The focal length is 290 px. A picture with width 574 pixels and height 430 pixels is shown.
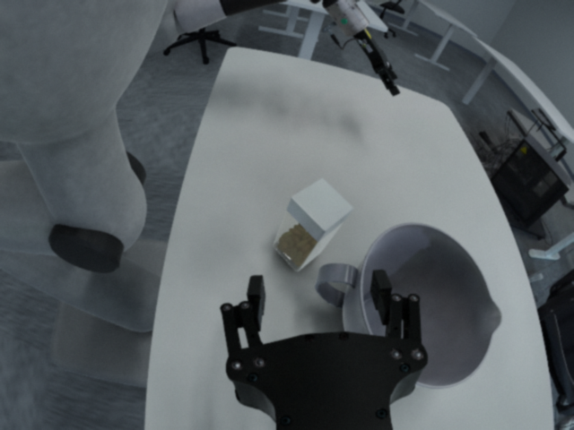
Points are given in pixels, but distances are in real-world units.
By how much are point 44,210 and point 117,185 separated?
11.7cm

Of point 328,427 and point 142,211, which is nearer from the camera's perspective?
point 328,427

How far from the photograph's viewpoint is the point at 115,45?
0.407 ft

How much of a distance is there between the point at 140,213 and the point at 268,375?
30.3cm

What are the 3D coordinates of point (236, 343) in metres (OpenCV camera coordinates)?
(-0.024, 0.062, 0.128)

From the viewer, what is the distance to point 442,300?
15.14 inches

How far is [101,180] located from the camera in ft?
0.815

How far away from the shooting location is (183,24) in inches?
16.54

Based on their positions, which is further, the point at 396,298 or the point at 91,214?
the point at 91,214

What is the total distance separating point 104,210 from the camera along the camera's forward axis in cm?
27.5

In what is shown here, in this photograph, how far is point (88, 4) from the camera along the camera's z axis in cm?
8.4

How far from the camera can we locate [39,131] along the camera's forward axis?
0.124m

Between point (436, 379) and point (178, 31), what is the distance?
0.682 metres

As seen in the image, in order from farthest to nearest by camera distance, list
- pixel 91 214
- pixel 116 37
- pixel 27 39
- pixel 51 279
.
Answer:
1. pixel 51 279
2. pixel 91 214
3. pixel 116 37
4. pixel 27 39

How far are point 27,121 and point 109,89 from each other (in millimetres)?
61

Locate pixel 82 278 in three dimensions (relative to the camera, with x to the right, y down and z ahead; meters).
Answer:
(-0.427, 0.132, 0.489)

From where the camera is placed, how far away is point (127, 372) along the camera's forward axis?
2.101ft

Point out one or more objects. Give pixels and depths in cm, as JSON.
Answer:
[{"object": "white lid", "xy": [325, 213], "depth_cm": 33.3}]
